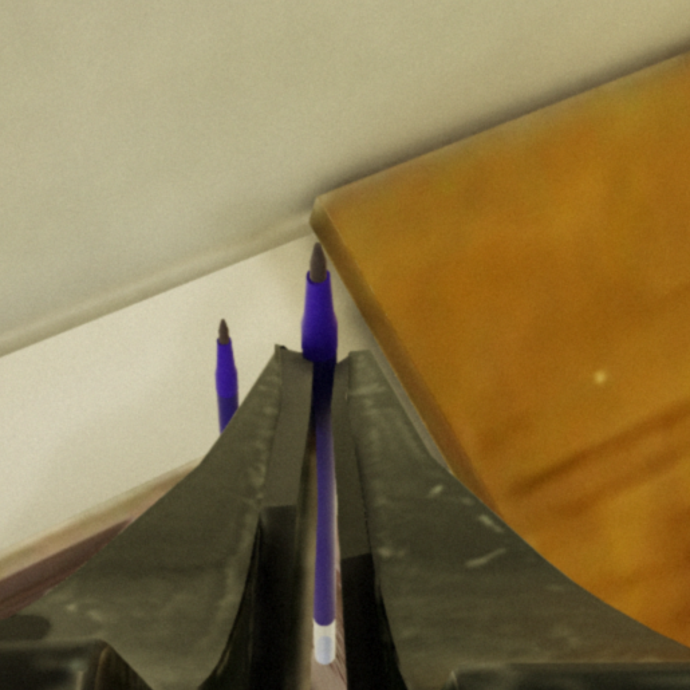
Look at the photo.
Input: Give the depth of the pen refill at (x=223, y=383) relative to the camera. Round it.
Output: Approximately 22cm
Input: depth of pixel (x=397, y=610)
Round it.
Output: Approximately 8cm
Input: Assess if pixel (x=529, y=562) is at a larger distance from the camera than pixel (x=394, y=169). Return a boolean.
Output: False
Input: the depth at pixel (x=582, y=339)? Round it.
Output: Approximately 35cm
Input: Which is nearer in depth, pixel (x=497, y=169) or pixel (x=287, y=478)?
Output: Pixel (x=287, y=478)
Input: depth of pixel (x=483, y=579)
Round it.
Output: Approximately 8cm
